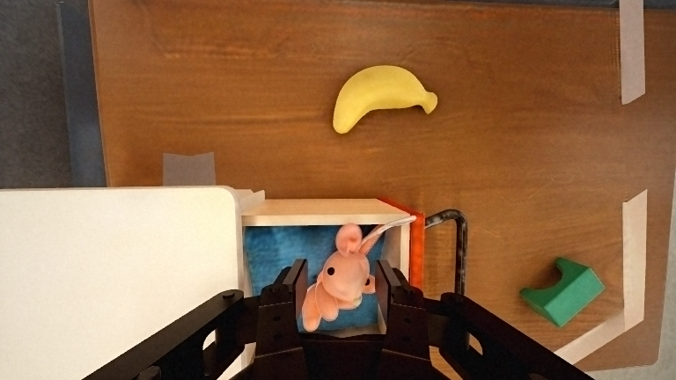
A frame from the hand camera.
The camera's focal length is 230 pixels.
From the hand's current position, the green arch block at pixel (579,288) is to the right.
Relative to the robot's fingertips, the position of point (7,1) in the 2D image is higher.
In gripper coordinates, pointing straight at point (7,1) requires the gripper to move up.
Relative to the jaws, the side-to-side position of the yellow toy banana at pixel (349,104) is 0.3 inches to the right.
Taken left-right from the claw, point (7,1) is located 11.5 inches to the left.
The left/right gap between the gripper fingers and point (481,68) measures 5.4 inches to the right.
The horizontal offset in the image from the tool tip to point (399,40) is 2.1 inches to the right.
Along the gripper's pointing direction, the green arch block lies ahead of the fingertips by 3.1 inches.
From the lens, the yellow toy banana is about 7.7 inches away.
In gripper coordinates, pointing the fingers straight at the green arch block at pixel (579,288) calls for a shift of 9.0 inches to the right and 1.8 inches down.
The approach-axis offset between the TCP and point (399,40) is 3.6 inches.
